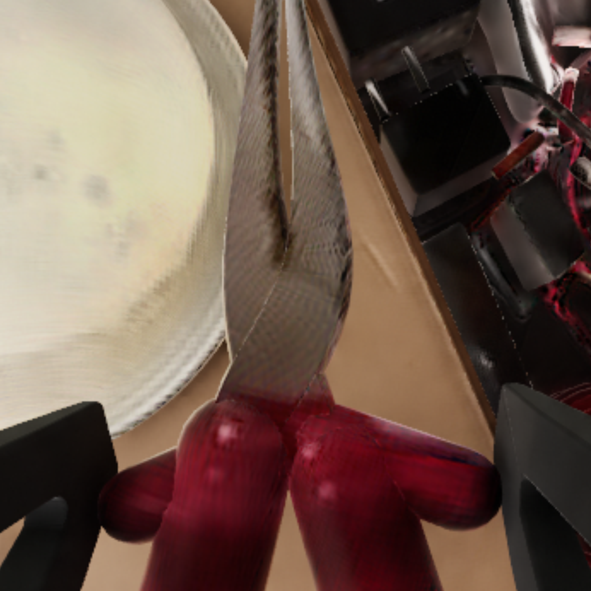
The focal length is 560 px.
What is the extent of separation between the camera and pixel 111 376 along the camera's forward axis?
0.129 meters

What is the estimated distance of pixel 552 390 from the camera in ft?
0.743

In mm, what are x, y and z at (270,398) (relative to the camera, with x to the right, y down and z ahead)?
(-3, 16, 84)

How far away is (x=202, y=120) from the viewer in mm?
129

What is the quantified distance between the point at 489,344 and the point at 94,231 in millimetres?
150

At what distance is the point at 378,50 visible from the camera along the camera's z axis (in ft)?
0.735

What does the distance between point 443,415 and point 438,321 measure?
24 millimetres

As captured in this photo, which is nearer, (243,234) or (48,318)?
(243,234)

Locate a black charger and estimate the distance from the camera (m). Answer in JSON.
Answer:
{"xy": [444, 125], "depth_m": 0.207}

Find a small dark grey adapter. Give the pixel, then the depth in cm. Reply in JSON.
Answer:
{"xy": [533, 245], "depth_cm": 19.5}

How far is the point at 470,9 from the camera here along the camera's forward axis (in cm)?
21.8

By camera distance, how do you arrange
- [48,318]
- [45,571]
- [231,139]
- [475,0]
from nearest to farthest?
[45,571]
[48,318]
[231,139]
[475,0]

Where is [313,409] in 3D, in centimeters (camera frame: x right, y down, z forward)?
(0.3, 1.7, 8.3)

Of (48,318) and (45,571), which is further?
(48,318)

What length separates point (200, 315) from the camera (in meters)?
0.135

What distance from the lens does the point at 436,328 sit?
138 millimetres

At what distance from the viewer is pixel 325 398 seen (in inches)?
3.27

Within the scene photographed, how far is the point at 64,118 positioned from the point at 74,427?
0.180 feet
